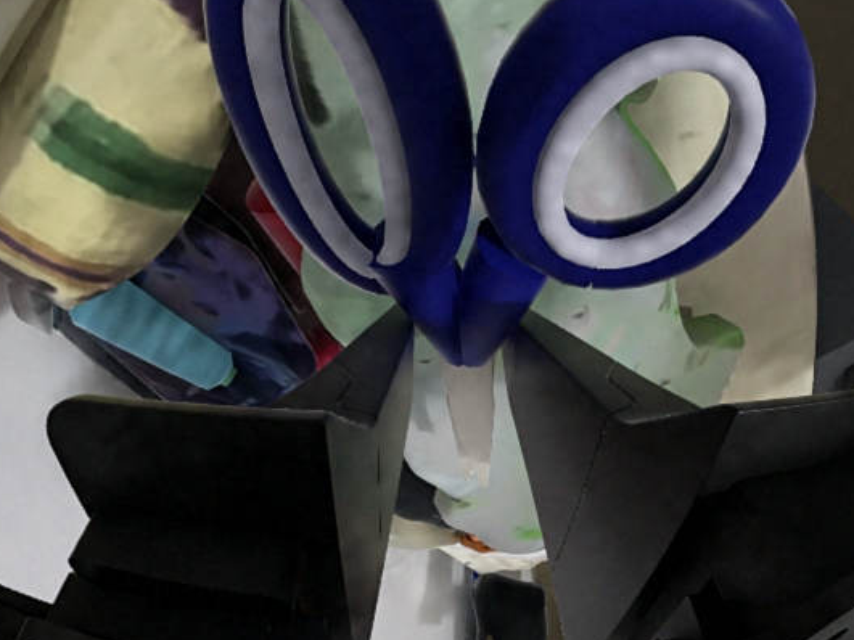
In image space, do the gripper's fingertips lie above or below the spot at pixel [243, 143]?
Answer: Below.
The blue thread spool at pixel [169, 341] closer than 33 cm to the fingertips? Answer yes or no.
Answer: Yes.
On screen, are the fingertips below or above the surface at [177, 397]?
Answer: Above.
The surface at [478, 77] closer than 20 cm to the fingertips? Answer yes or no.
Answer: Yes.
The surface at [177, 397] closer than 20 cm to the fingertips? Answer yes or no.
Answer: No.
